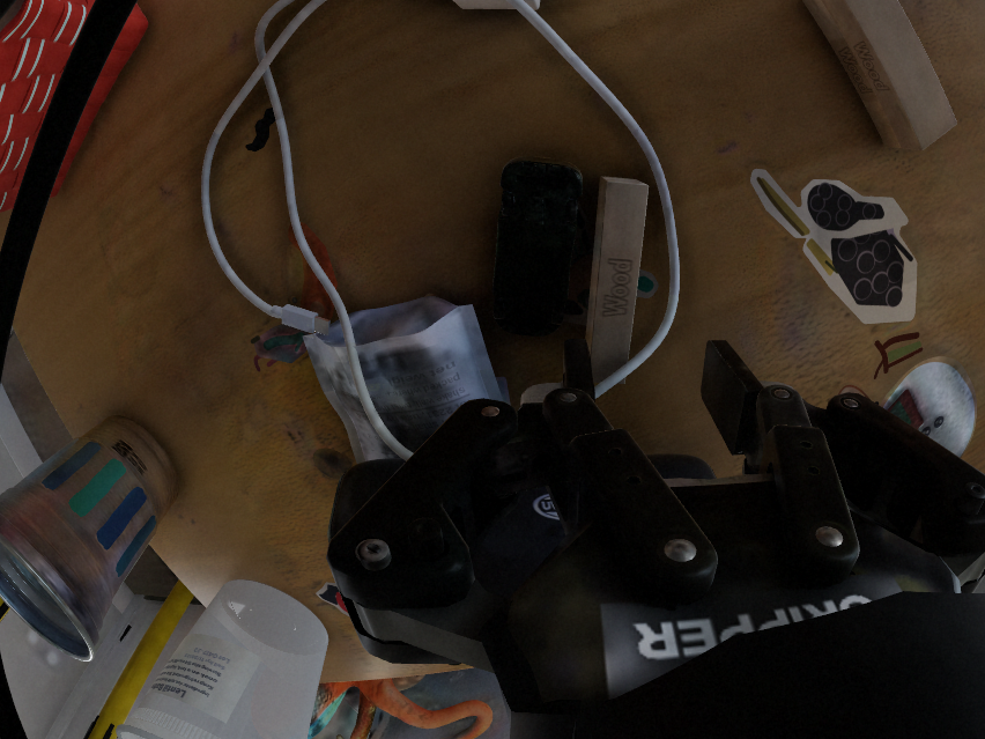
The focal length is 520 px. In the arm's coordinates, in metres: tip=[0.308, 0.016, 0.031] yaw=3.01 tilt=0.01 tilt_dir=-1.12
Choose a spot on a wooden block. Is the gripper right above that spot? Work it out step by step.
Wooden block: at (617, 288)
Where the gripper would land: (626, 319)
Error right in the picture: about -0.008 m
Error up in the picture: about 0.021 m
Picture right, in the arm's axes = (cos(yaw), sin(yaw)) = (cos(3.01), sin(3.01)) = (-0.991, 0.131)
Picture up, in the arm's axes = (-sin(yaw), cos(yaw)) = (-0.131, -0.991)
Move = error right * picture right + error up * picture up = -0.008 * (-0.991, 0.131) + 0.021 * (-0.131, -0.991) = (0.005, -0.022) m
Target = tip + move = (0.308, 0.016) + (0.005, -0.022) = (0.313, -0.006) m
Length of the move = sqrt(0.005^2 + (-0.022)^2) = 0.023 m
Lined up (within 0.02 m)? 0.023 >= 0.02, so no
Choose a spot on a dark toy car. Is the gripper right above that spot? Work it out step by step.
Dark toy car: at (552, 215)
Where the gripper would land: (626, 319)
Error right in the picture: about -0.031 m
Error up in the picture: about 0.045 m
Picture right, in the arm's axes = (cos(yaw), sin(yaw)) = (cos(3.01), sin(3.01)) = (-0.991, 0.131)
Picture up, in the arm's axes = (-sin(yaw), cos(yaw)) = (-0.131, -0.991)
Move = error right * picture right + error up * picture up = -0.031 * (-0.991, 0.131) + 0.045 * (-0.131, -0.991) = (0.025, -0.049) m
Target = tip + move = (0.308, 0.016) + (0.025, -0.049) = (0.333, -0.033) m
Length of the move = sqrt(0.025^2 + (-0.049)^2) = 0.055 m
Lined up (within 0.02 m)? 0.055 >= 0.02, so no
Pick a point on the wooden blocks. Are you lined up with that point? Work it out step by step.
Wooden blocks: at (910, 67)
Where the gripper would land: (626, 319)
Error right in the picture: about 0.101 m
Error up in the picture: about 0.114 m
Picture right, in the arm's axes = (cos(yaw), sin(yaw)) = (cos(3.01), sin(3.01)) = (-0.991, 0.131)
Picture up, in the arm's axes = (-sin(yaw), cos(yaw)) = (-0.131, -0.991)
Move = error right * picture right + error up * picture up = 0.101 * (-0.991, 0.131) + 0.114 * (-0.131, -0.991) = (-0.115, -0.100) m
Target = tip + move = (0.308, 0.016) + (-0.115, -0.100) = (0.193, -0.084) m
Length of the move = sqrt((-0.115)^2 + (-0.100)^2) = 0.152 m
Lined up (within 0.02 m)? 0.152 >= 0.02, so no
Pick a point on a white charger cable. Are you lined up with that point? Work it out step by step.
White charger cable: at (290, 318)
Where the gripper would land: (626, 319)
Error right in the picture: about -0.137 m
Error up in the picture: about 0.007 m
Picture right, in the arm's axes = (cos(yaw), sin(yaw)) = (cos(3.01), sin(3.01)) = (-0.991, 0.131)
Picture up, in the arm's axes = (-sin(yaw), cos(yaw)) = (-0.131, -0.991)
Move = error right * picture right + error up * picture up = -0.137 * (-0.991, 0.131) + 0.007 * (-0.131, -0.991) = (0.135, -0.025) m
Target = tip + move = (0.308, 0.016) + (0.135, -0.025) = (0.443, -0.009) m
Length of the move = sqrt(0.135^2 + (-0.025)^2) = 0.137 m
Lined up (within 0.02 m)? 0.137 >= 0.02, so no
